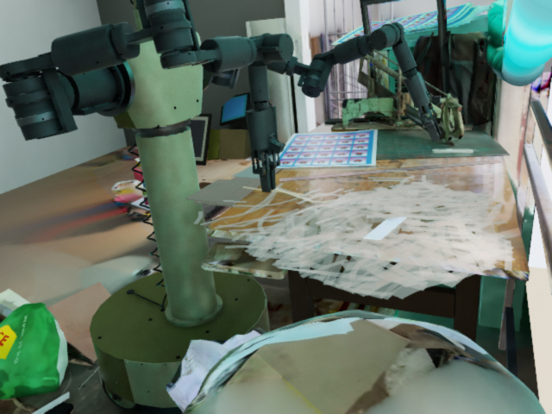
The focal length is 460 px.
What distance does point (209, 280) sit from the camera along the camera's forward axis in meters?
1.46

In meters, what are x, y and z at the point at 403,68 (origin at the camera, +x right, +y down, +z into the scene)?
(0.386, -0.420, 1.393)

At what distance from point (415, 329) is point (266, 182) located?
0.63 m

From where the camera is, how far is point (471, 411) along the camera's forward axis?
49.8cm

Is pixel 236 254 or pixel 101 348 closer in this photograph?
pixel 236 254

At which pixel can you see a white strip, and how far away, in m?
(382, 229), 0.904 m

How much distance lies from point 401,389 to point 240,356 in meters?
0.22

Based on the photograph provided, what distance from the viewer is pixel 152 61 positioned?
1121 millimetres

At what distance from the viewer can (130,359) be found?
4.346ft

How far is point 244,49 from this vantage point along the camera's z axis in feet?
3.13

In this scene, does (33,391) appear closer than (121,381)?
No

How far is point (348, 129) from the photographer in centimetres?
187.0

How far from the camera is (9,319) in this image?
1.77 meters

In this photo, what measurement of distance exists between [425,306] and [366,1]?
1.30 metres

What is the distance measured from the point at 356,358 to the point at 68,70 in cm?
73.2

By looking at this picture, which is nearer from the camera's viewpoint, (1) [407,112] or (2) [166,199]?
(2) [166,199]

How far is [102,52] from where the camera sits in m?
0.84

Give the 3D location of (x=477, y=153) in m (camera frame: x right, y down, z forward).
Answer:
(0.622, -0.167, 1.419)
